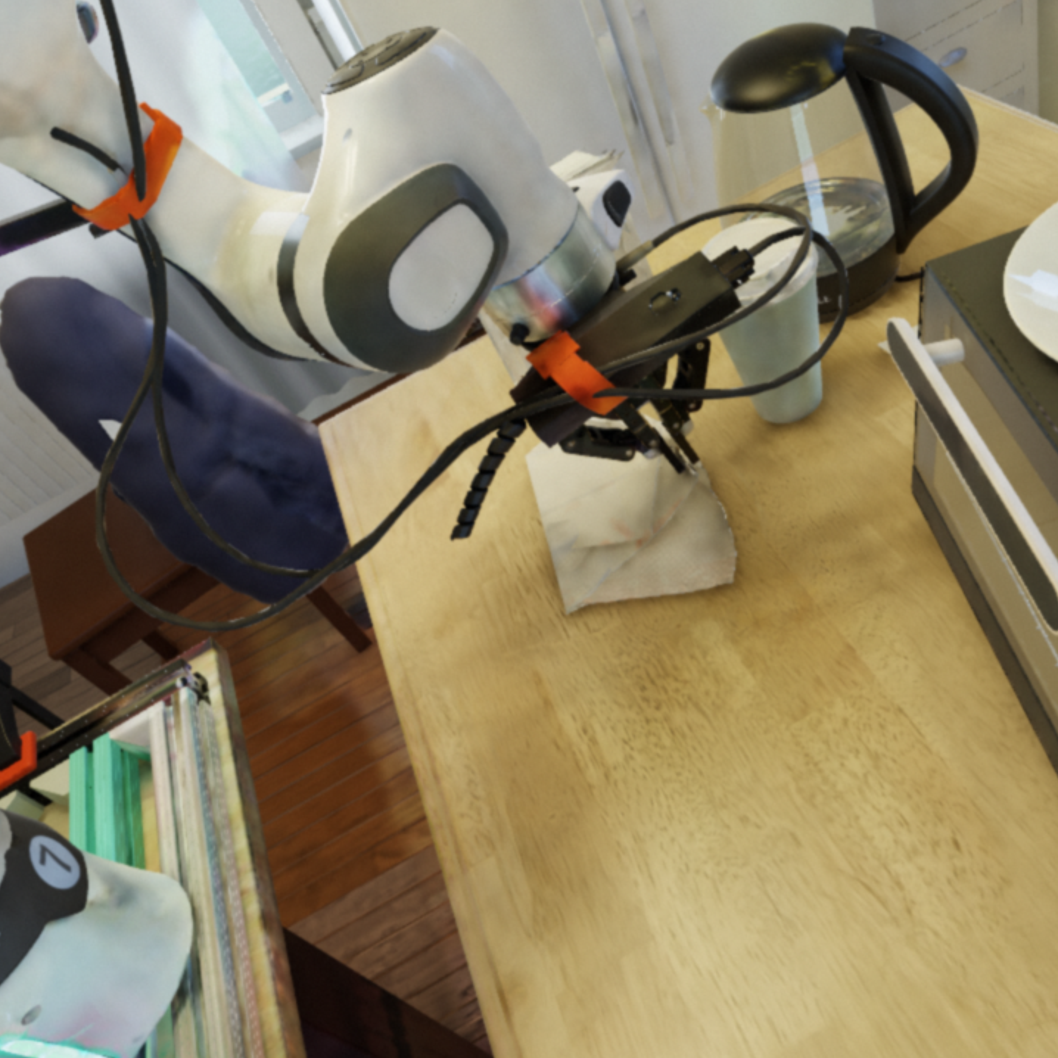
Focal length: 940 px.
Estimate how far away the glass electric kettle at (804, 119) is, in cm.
75.9
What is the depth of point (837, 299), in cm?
81.2
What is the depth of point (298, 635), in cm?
213.4
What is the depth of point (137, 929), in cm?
59.5
